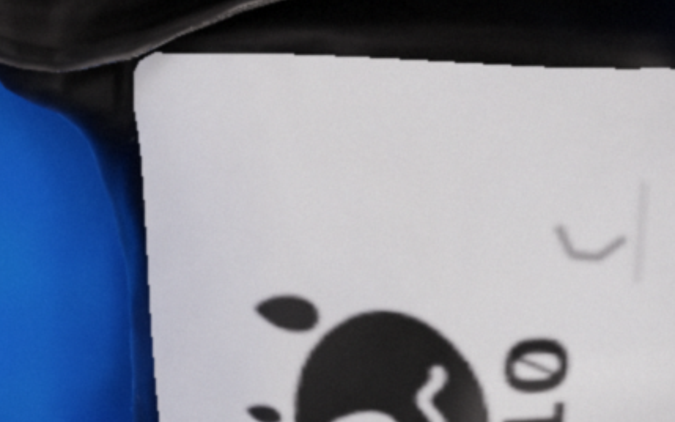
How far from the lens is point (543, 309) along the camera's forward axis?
0.07 meters

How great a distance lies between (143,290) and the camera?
83 mm

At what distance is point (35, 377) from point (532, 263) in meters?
0.08

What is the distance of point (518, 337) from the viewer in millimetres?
66

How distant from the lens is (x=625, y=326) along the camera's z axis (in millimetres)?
66

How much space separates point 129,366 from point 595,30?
0.08 m

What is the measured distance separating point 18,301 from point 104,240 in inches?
0.56

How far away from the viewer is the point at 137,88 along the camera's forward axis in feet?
0.24

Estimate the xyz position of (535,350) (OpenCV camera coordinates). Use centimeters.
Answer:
(1.7, 1.2, 6.7)

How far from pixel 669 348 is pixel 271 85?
41 millimetres

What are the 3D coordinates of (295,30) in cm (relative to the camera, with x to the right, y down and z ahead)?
(-0.3, -1.5, 6.6)

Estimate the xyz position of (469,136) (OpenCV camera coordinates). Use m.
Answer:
(0.011, -0.006, 0.065)

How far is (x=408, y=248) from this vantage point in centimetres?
6.6

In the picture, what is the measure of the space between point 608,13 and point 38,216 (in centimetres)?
7.4

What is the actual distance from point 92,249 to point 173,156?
0.04m

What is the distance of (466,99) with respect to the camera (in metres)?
0.06

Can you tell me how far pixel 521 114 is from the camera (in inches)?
2.53

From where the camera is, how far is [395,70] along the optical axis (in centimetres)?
6.5
